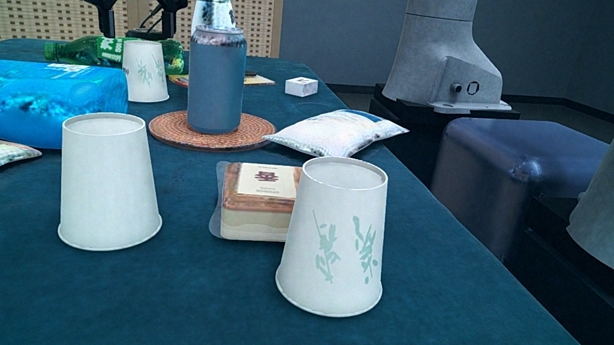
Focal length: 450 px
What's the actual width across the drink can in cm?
6

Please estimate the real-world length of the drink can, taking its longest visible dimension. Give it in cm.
13

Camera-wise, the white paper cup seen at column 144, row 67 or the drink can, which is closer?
drink can

